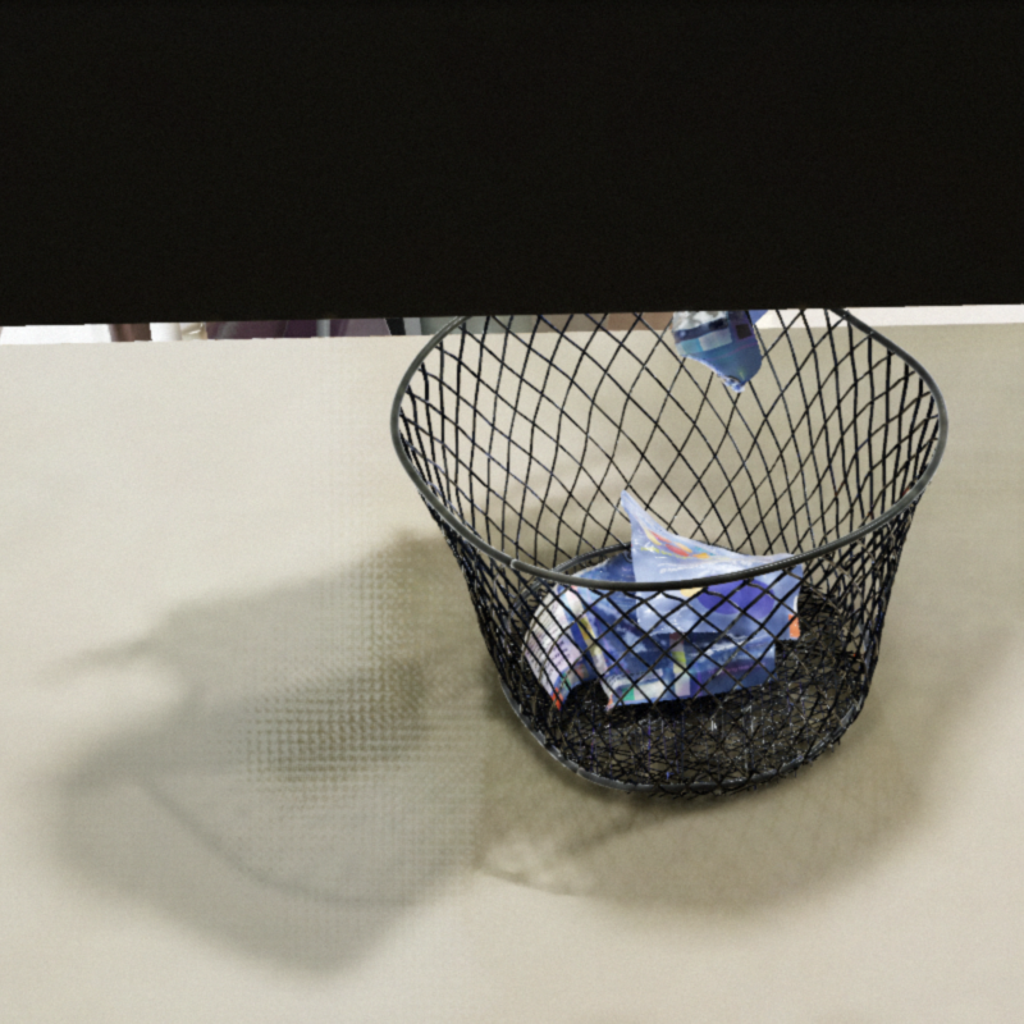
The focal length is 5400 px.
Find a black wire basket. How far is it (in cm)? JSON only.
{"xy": [432, 499], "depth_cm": 183.6}
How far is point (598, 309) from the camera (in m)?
1.317
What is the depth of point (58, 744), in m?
1.929
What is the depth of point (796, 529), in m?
1.939
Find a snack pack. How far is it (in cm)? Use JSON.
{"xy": [732, 352], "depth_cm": 181.1}
